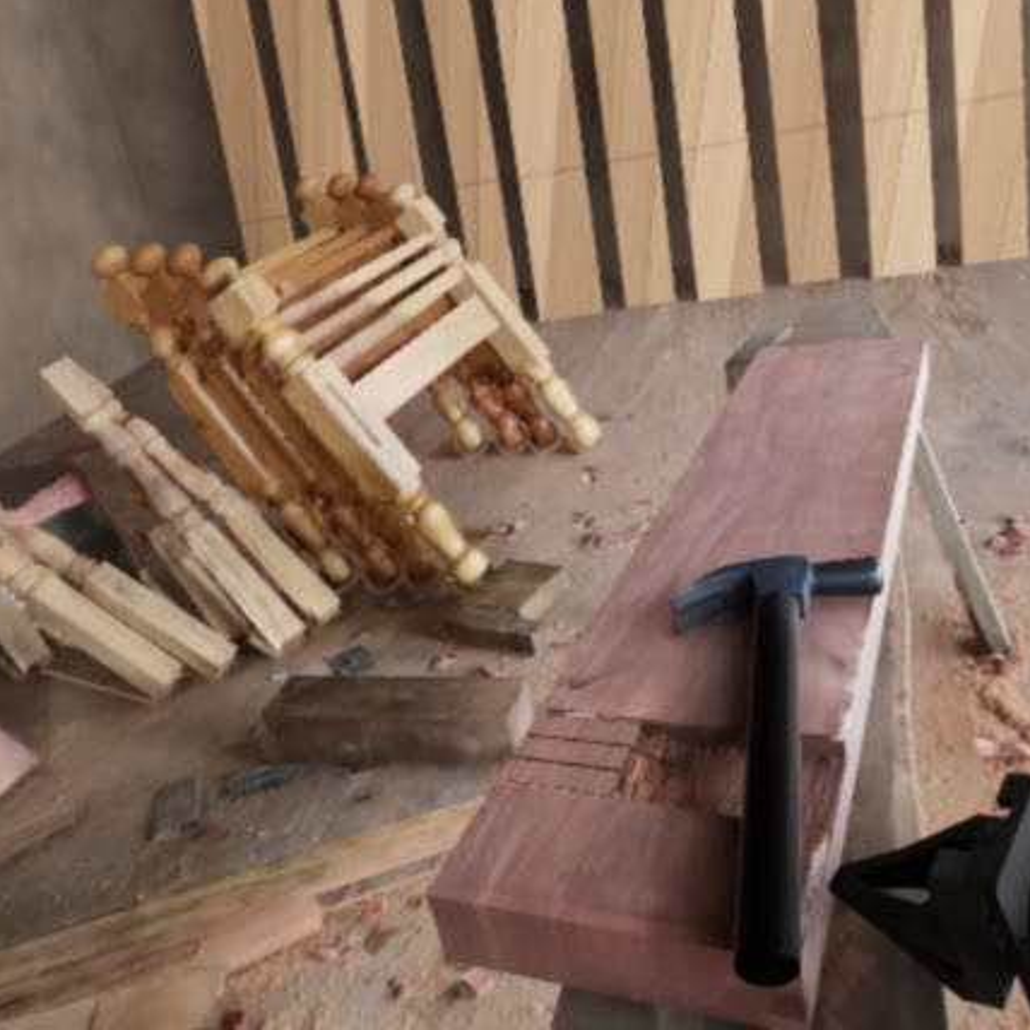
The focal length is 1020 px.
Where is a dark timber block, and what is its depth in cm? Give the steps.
Location: (494, 706)
Edge pixels: (397, 676), (397, 769)
Span in pixels = 769 - 676 = 93 px
Physical span: about 12.1 cm
Distance from the camera = focal length * physical span / span in pixels = 1020 * 12.1 / 93 = 132.7 cm
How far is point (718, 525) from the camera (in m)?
0.77
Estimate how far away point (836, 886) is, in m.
0.48
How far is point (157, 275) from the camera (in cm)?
154.7
